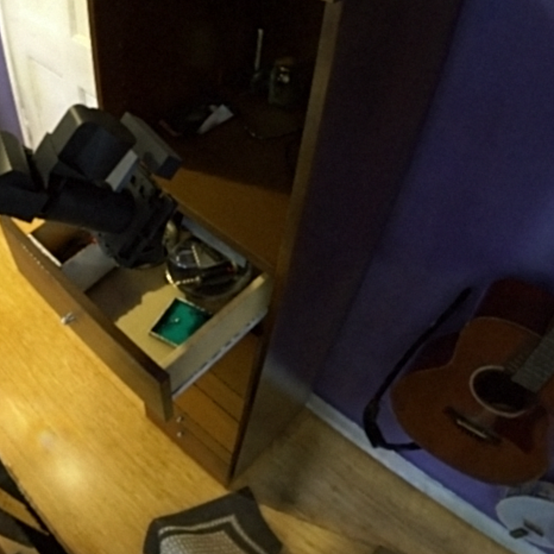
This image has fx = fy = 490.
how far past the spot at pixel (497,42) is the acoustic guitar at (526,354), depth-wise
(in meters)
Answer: The acoustic guitar at (526,354) sits 0.10 m further back.
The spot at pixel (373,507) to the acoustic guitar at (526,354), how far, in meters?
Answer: ~0.97 m
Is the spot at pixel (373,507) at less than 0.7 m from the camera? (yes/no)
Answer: no
